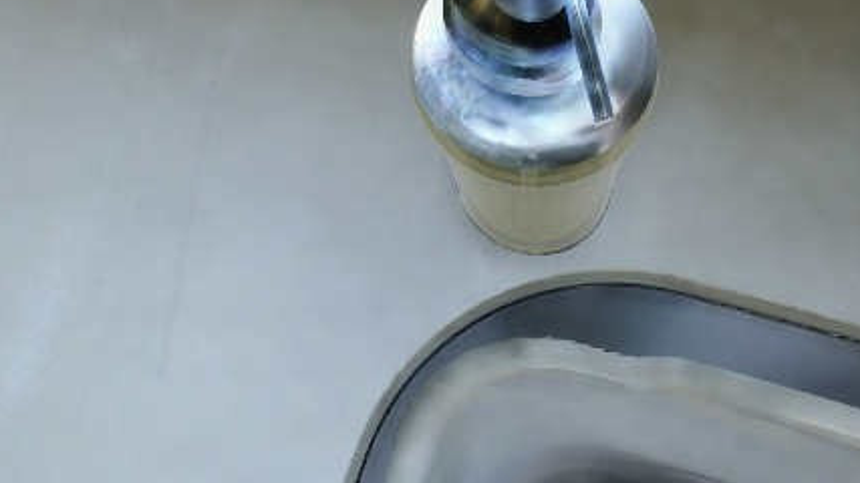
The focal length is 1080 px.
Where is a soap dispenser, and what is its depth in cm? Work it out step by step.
Pixel: (484, 57)
Edge pixels: (413, 101), (646, 10)
Size in pixels = √((646 − 413)² + (101 − 10)²) = 250 px
Real size ≈ 6.6 cm
Depth = focal length × real size / size in pixels = 1080 × 6.6 / 250 = 28.5 cm
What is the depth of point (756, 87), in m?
0.396
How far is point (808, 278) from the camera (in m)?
0.375
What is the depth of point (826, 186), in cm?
38.3
